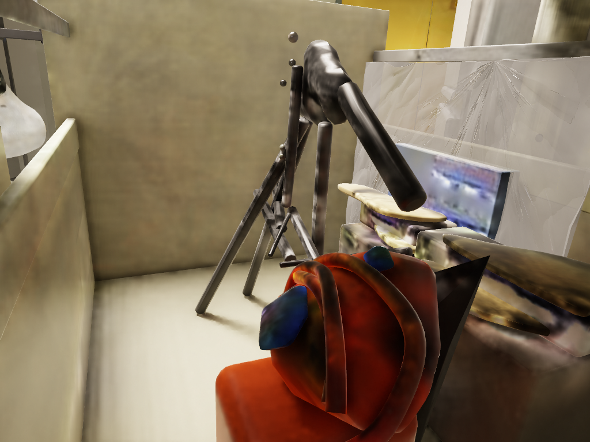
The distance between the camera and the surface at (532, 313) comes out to 22.4 centimetres.
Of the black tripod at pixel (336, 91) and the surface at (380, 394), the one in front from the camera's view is the surface at (380, 394).
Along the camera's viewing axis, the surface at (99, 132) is 38.9 centimetres out.
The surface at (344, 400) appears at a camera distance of 12.5 centimetres.
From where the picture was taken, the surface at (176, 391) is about 29.3 centimetres away.
